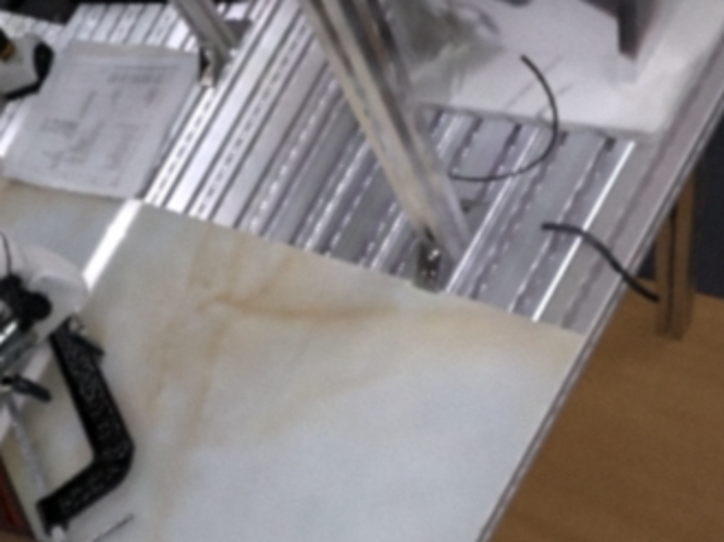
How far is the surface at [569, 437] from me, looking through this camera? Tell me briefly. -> 132.4 centimeters from the camera.
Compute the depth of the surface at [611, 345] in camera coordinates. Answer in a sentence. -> Its depth is about 138.5 centimeters.
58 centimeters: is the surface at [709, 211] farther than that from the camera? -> yes
